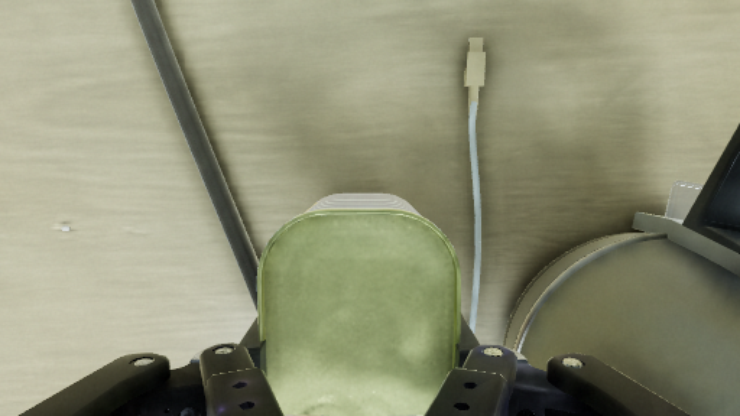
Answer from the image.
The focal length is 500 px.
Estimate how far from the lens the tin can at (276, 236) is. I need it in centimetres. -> The tin can at (276, 236) sits about 13.7 centimetres away.
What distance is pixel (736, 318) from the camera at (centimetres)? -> The depth is 15.6 centimetres.
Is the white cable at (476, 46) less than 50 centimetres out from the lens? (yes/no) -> yes
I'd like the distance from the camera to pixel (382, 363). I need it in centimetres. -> Pixel (382, 363) sits about 14.3 centimetres away.
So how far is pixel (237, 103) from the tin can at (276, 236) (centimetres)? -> Around 13.2 centimetres.
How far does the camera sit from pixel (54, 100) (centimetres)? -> 24.7 centimetres from the camera.
